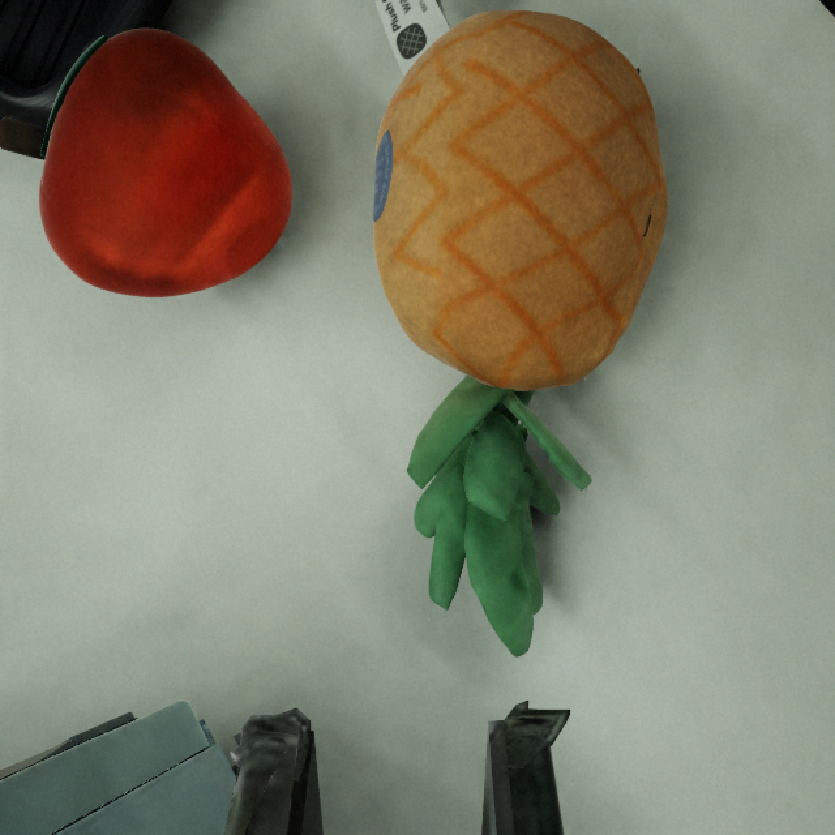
distance, fingertips to the spot at pixel column 535, row 183 (inches):
6.0
end effector lateral offset to the red toy apple at column 120, row 170 (inches; count right as positive):
-3.3
L/R of the pineapple plushy at column 501, row 132 w.r.t. gripper:
right
forward gap from the fingertips along the tool axis to the pineapple plushy at column 501, row 132 (inches):
5.9
